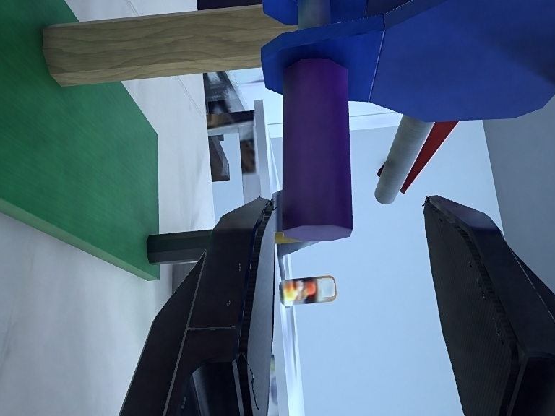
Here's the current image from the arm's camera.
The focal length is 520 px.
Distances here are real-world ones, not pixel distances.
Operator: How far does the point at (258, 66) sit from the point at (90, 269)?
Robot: 13.2 centimeters.
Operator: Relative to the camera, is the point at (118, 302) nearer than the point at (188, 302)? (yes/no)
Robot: No.
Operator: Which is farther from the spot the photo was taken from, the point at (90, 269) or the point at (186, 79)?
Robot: The point at (186, 79).
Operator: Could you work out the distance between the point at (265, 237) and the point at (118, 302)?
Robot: 23.3 centimeters.
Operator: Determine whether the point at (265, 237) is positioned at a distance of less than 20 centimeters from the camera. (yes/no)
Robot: Yes.
